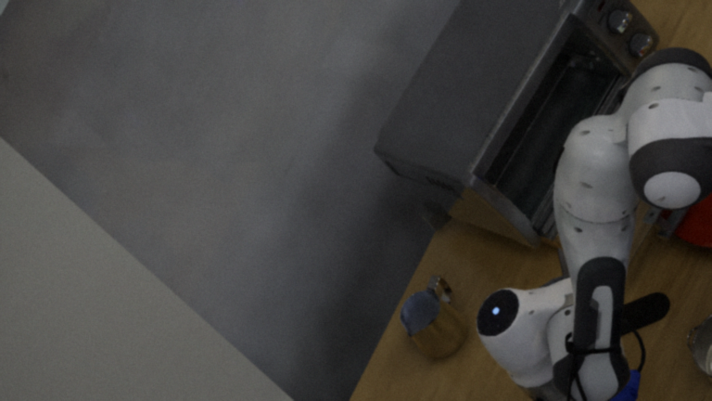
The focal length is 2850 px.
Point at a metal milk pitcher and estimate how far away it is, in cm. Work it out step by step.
Pixel: (435, 328)
Edge pixels: (413, 293), (461, 346)
Apparent size = √((461 - 413)² + (346 - 293)²) = 72 px
Actual size ≈ 10.8 cm
Distance = focal length · actual size / apparent size = 2850 · 10.8 / 72 = 427.5 cm
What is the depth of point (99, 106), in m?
4.138
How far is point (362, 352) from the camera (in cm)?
468.1
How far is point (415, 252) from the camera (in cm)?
474.7
